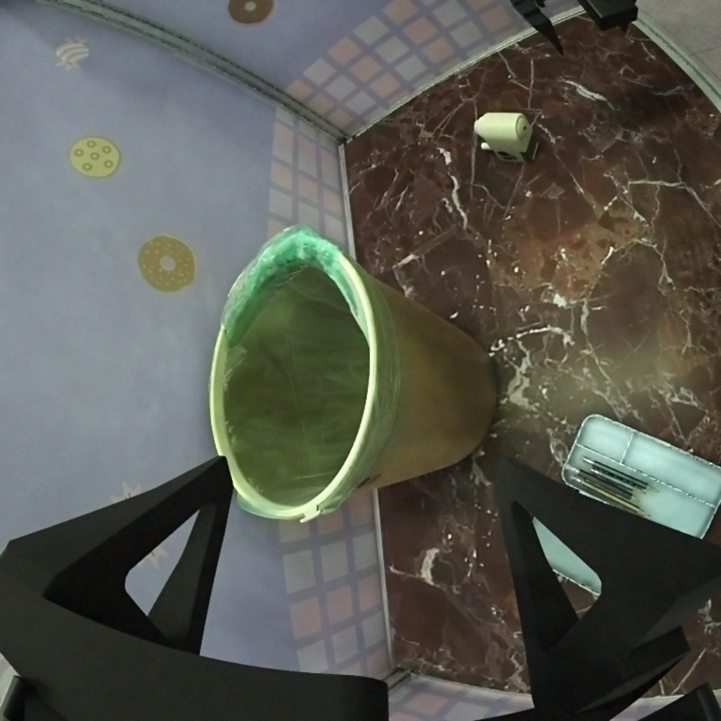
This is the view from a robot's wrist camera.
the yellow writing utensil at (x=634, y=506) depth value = 31 centimeters
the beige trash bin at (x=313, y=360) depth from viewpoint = 50 centimeters
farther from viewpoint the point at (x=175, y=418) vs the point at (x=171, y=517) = the point at (x=175, y=418)
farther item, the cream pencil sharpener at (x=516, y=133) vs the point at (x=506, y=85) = the point at (x=506, y=85)
